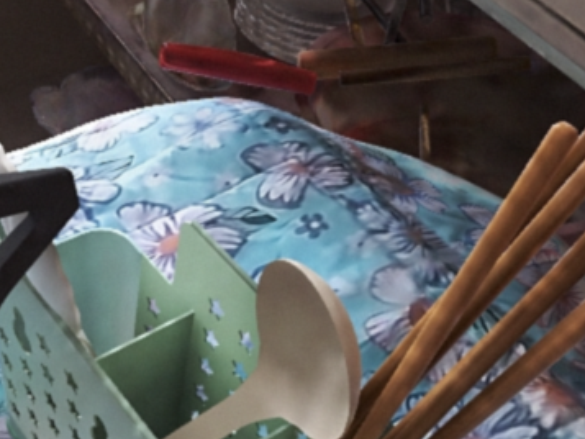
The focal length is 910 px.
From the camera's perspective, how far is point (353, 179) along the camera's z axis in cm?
57.9

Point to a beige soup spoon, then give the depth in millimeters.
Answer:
[295,390], 310 millimeters

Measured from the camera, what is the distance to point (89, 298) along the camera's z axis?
0.417 m

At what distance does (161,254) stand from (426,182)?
7.76 inches

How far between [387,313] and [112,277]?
0.533ft

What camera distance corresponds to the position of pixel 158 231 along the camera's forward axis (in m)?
0.529

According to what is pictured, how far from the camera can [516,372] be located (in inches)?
9.37

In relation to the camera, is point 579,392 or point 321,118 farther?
point 321,118

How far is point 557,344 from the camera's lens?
0.227 metres

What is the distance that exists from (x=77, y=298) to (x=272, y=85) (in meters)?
0.337

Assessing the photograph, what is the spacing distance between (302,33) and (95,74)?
358mm

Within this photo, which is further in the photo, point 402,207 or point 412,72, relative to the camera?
point 412,72

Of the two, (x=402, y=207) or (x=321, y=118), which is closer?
(x=402, y=207)

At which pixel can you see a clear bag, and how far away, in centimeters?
[205,18], 81.1 centimeters

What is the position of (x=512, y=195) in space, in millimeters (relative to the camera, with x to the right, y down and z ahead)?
(55, -6, 225)

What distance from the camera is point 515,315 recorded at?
0.232 meters

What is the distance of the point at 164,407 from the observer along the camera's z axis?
0.394 m

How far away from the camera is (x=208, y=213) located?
0.543 meters

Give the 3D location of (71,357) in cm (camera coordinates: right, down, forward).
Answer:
(-7.4, 4.6, 30.9)
